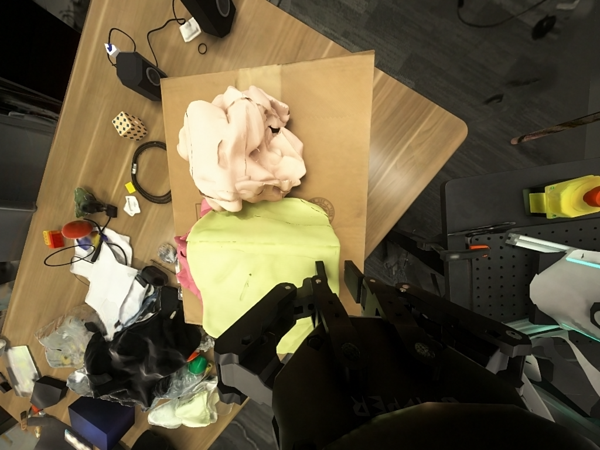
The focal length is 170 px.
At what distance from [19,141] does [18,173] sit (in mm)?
160

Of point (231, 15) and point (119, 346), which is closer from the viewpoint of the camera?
point (231, 15)

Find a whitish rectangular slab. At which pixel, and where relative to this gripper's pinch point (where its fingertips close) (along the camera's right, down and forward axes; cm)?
(20, 368), offset (-153.8, 72.7, 76.7)

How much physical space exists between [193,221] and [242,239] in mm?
214

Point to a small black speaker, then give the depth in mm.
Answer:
[142, 71], 482 mm

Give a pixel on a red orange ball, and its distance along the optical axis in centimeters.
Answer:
[72, 233], 64.6 centimeters

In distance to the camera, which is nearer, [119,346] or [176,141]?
[176,141]

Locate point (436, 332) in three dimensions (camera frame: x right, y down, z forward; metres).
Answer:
(0.081, 0.064, 0.104)

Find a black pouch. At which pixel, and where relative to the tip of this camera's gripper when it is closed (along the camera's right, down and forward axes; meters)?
(149, 275), offset (-0.597, 0.144, 0.483)

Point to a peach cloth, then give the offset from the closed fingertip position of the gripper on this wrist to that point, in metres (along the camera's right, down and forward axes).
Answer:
(251, 154), offset (-0.098, -0.140, 0.069)

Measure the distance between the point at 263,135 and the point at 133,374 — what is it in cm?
99.0

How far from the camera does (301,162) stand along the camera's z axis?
259 mm

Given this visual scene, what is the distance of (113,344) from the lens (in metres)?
0.63

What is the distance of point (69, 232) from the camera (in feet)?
2.10

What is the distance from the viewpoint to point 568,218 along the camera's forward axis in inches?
15.82

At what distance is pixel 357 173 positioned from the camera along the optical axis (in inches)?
10.50

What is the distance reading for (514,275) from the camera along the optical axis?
425mm

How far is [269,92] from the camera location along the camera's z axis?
0.888 ft

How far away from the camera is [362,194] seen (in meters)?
0.27

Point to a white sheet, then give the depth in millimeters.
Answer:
(115, 273), 669 millimeters

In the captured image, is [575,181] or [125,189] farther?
[125,189]

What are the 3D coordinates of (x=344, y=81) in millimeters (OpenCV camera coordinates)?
(64, -208, 251)

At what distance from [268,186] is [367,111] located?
0.18 metres
